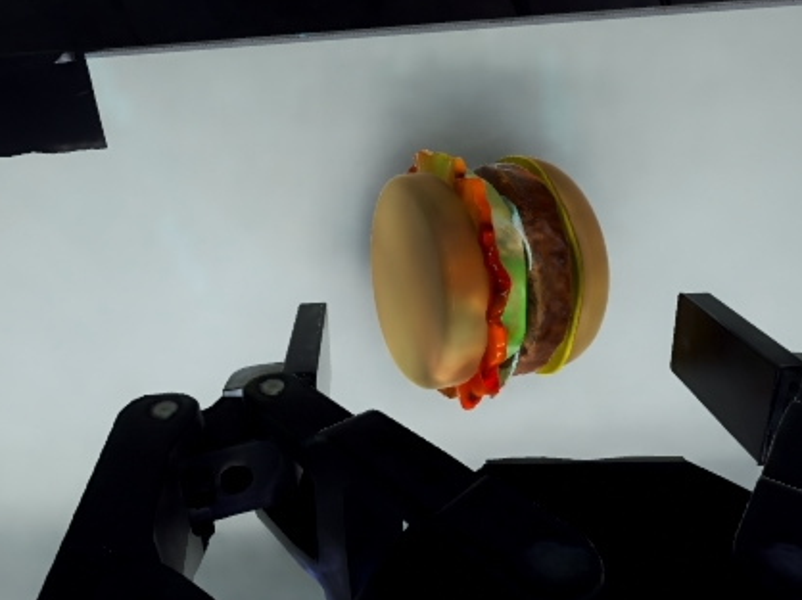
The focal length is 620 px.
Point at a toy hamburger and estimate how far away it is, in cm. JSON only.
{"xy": [469, 282], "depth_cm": 16.0}
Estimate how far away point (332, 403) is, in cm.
10.7
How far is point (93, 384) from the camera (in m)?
0.265
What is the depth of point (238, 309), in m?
0.250
